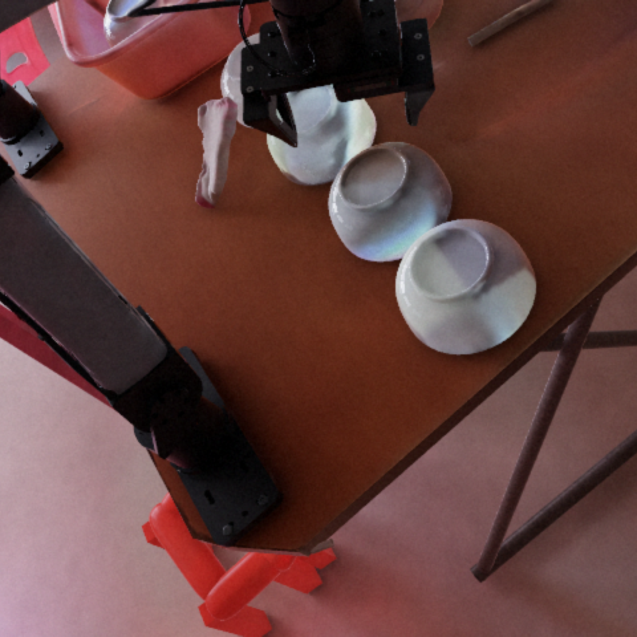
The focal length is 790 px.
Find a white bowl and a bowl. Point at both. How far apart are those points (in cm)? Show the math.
White bowl: pixel (463, 293), depth ≈ 60.9 cm
Bowl: pixel (382, 194), depth ≈ 69.8 cm
Gap in the image plane ≈ 10.6 cm
Depth gap = 69.8 − 60.9 = 8.9 cm
Straight-line distance = √(gap in the image plane² + depth gap²) = √(10.6² + 8.9²) = 13.8 cm
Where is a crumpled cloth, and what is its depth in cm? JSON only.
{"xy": [223, 125], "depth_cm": 77.7}
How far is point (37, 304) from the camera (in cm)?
50.5
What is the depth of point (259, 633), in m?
1.381
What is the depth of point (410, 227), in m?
0.692
